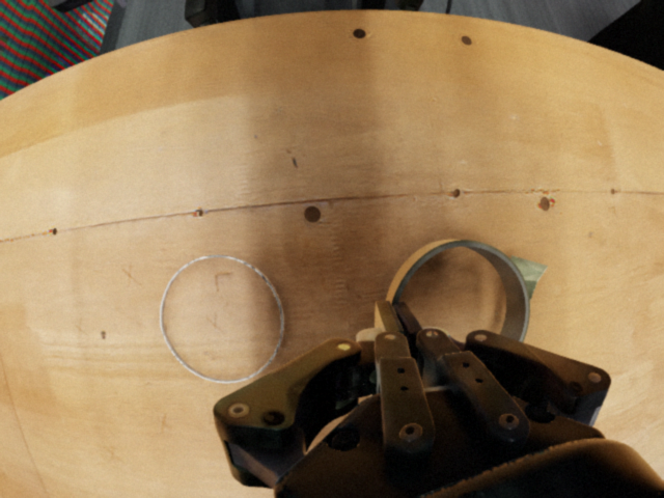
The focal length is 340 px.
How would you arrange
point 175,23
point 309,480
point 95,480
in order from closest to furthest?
point 309,480, point 95,480, point 175,23

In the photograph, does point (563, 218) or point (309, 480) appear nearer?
point (309, 480)

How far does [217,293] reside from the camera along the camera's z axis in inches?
7.72

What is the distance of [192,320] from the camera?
0.195m

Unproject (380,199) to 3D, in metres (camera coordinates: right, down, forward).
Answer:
(0.029, -0.029, 0.199)

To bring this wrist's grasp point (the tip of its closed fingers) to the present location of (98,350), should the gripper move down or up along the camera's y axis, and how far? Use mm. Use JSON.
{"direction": "down", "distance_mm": 36}

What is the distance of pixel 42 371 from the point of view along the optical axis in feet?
0.628

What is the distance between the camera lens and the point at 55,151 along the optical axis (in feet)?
0.645

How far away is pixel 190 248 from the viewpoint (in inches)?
7.74

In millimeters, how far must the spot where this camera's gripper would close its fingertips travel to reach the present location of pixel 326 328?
44

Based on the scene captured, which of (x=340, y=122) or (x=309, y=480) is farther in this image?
(x=340, y=122)

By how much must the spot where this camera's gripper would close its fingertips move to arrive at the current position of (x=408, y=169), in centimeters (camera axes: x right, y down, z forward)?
(1.7, -8.4, 3.1)

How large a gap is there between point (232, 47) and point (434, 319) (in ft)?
0.740

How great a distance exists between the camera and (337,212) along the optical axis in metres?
0.199

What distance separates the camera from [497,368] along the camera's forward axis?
0.351 ft

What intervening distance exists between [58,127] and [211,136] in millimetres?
144

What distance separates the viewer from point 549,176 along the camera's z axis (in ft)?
0.662

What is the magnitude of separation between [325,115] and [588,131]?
0.683 ft

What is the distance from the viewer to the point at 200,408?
7.63 inches

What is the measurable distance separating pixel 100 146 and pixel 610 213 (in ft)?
1.275

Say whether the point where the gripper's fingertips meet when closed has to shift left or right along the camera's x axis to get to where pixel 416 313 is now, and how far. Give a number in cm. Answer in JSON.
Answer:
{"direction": "right", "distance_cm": 2.2}

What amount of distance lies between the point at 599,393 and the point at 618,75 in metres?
0.308

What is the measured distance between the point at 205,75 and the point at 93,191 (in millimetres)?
113

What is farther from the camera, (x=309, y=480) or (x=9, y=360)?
(x=9, y=360)

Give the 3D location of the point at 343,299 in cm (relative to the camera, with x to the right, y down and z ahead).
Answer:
(0.7, 3.0, 19.7)

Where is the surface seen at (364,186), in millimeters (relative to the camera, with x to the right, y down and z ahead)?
(19, -37, 199)

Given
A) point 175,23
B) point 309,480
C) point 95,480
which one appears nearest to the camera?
point 309,480
